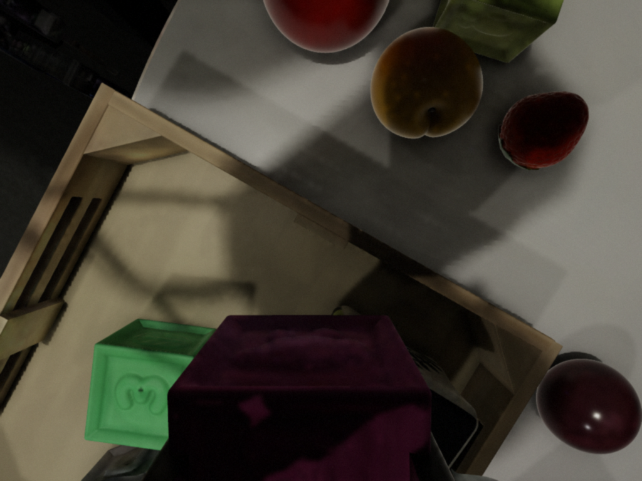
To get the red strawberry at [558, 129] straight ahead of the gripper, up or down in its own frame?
Up

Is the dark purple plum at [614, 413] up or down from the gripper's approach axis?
Down

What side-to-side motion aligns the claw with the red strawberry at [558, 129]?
5.2 inches to the right

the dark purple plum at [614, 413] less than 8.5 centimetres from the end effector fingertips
No

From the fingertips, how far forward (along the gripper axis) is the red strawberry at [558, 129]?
About 4.7 inches

